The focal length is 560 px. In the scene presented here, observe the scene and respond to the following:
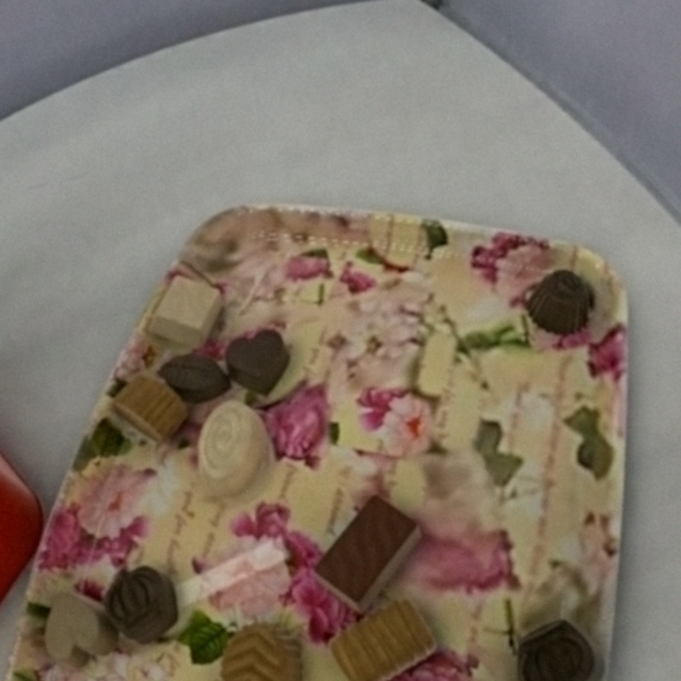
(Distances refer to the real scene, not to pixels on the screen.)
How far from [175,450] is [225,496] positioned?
1.34 inches

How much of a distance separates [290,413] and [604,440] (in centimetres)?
12.6

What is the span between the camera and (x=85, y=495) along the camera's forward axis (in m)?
0.213

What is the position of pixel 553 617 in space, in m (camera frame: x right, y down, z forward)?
(0.072, 0.093, 0.166)

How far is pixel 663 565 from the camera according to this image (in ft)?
0.572

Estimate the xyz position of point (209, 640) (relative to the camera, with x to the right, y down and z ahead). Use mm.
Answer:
(-51, 101, 177)

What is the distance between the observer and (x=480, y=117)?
0.372 metres

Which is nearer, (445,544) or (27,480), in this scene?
(445,544)

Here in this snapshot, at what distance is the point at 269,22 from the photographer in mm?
538

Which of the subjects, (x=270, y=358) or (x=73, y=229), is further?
(x=73, y=229)

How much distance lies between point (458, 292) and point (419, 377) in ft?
0.171

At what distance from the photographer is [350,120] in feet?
1.246

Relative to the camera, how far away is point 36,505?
0.220 m

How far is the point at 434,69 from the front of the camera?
1.399 feet

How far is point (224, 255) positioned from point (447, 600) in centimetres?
20.5

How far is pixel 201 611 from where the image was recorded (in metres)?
0.184

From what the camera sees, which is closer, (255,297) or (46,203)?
(255,297)

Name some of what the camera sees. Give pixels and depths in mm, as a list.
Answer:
- beige heart chocolate (68, 621): 174 mm
